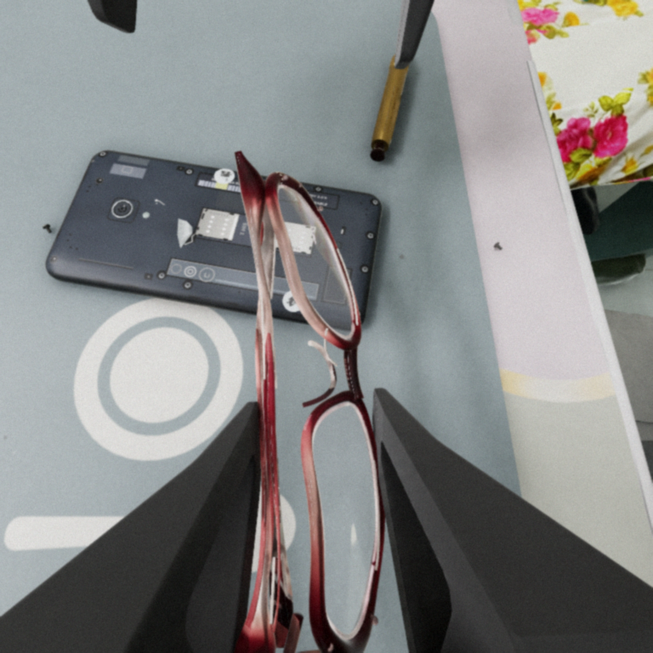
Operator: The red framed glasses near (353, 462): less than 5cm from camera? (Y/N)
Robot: N
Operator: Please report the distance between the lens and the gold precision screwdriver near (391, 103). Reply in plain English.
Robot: About 21.8cm.
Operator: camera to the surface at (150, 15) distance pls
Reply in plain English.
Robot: Looks like 24.8cm.
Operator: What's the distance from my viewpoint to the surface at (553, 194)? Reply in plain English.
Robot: Roughly 21.8cm from the viewpoint.
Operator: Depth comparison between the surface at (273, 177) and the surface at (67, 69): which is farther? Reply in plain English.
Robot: The surface at (67, 69) sits farther back.
